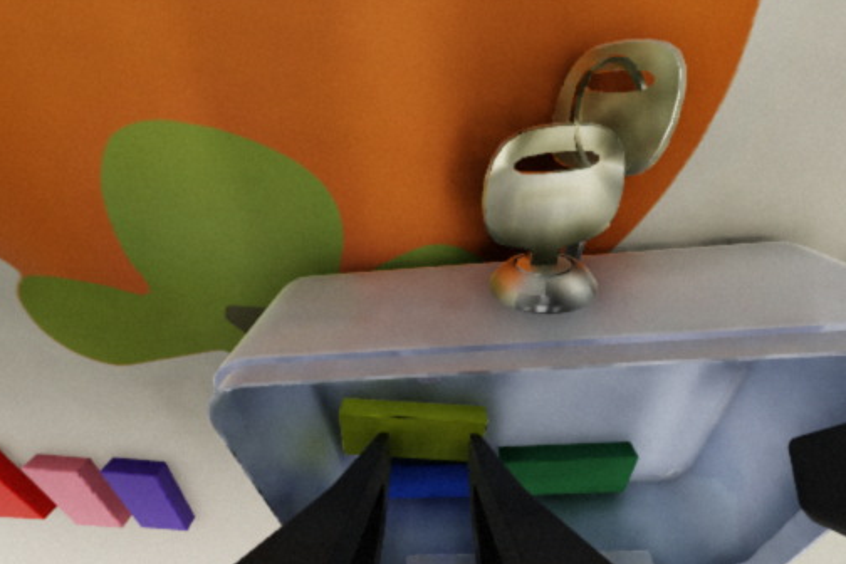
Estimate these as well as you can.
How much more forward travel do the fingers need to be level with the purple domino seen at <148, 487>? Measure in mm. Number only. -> 12
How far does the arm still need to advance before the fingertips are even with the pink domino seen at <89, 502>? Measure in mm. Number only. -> 14
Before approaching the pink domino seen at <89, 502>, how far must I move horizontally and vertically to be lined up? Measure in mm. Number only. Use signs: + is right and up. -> [-142, -45]
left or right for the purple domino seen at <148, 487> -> left
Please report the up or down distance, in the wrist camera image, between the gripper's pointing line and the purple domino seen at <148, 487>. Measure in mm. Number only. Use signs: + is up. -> -33
